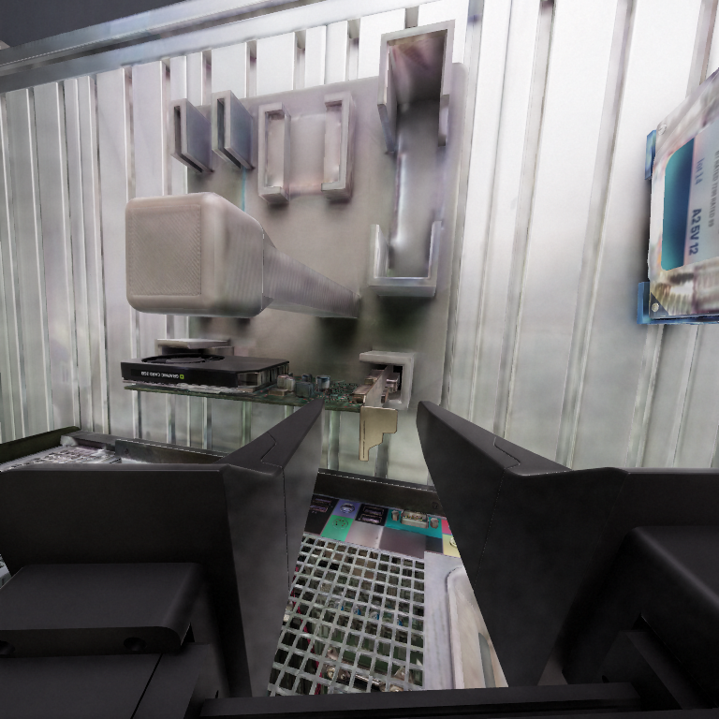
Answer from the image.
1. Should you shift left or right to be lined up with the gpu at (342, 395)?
My answer: left.
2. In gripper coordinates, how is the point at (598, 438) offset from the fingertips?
The fingertips need to go 151 millimeters right, 50 millimeters down and 49 millimeters forward.
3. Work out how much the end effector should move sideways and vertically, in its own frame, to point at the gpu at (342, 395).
To line the gripper up with the gpu at (342, 395) in its own frame, it should move 12 millimeters left and 14 millimeters down.
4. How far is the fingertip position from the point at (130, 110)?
About 353 millimeters straight-line.
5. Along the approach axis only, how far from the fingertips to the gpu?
45 millimeters forward.
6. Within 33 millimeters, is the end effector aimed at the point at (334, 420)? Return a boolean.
false
